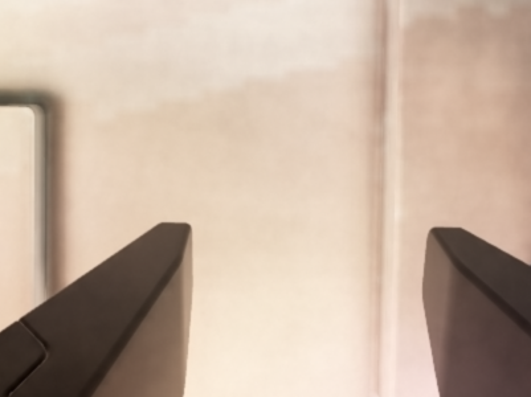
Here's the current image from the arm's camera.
which way to nudge the arm for the spot at [362, 371], left or right
right
Give the along-axis distance from the fingertip plane to the spot at [362, 371]. Use mm. Just the number.
43
